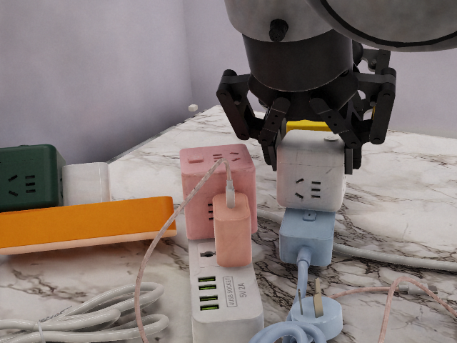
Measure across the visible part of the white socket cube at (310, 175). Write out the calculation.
Actual span: about 7.4 cm
Endpoints: (310, 210), (312, 130)
Span in pixels = sqrt((312 - 310)^2 + (210 - 130)^2) = 80 px
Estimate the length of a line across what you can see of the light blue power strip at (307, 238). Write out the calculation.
Actual span: about 4.3 cm
Endpoints: (279, 236), (333, 240)
Span in pixels = sqrt((333 - 279)^2 + (240 - 236)^2) = 54 px
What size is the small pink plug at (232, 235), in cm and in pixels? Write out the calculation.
Actual span: about 6.6 cm
Endpoints: (229, 180), (235, 267)
Span in pixels = sqrt((235 - 229)^2 + (267 - 180)^2) = 87 px
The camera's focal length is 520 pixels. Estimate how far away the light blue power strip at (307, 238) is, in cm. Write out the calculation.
Depth = focal length * actual span / span in pixels = 520 * 4.3 / 54 = 41.4 cm
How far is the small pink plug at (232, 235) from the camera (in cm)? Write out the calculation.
Depth = focal length * actual span / span in pixels = 520 * 6.6 / 87 = 39.4 cm
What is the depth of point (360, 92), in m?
0.76
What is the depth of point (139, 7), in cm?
76.7
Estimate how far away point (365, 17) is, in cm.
18.2
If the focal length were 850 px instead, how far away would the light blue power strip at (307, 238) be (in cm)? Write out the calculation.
Depth = focal length * actual span / span in pixels = 850 * 4.3 / 54 = 67.7 cm
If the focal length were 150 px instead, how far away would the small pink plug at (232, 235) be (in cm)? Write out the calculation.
Depth = focal length * actual span / span in pixels = 150 * 6.6 / 87 = 11.4 cm
